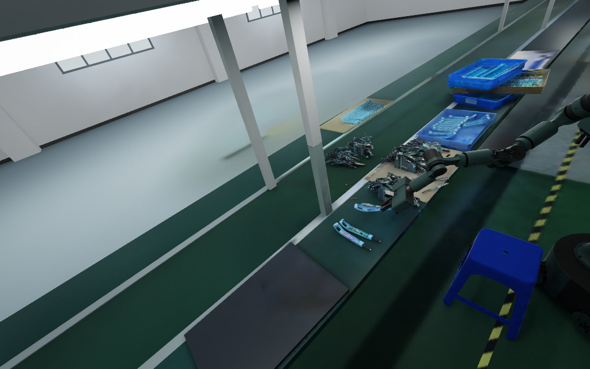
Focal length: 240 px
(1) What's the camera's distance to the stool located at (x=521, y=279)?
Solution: 1.16 m
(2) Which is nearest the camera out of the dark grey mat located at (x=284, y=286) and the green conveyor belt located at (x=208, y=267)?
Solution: The dark grey mat
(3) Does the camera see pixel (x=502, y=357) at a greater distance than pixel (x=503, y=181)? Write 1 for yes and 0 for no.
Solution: 0
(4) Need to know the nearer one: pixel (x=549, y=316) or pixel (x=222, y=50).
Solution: Pixel (x=222, y=50)
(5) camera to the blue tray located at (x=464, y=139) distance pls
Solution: 1.53 m
